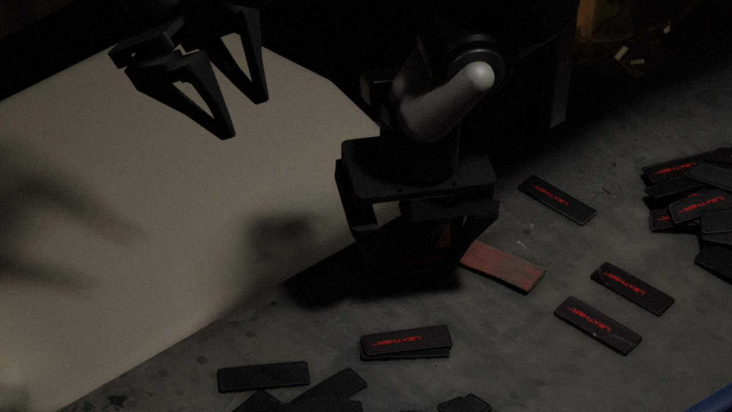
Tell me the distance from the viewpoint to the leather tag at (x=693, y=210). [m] 1.43 metres
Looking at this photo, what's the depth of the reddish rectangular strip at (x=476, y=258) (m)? 1.40 metres
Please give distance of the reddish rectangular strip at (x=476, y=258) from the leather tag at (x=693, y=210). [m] 0.18 metres
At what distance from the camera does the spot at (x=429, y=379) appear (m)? 1.32 metres
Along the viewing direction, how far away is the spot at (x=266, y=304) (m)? 1.37 metres
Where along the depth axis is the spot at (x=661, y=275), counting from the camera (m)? 1.40 metres
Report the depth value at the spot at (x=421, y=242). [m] 1.43 metres
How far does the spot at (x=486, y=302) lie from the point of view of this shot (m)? 1.38 metres
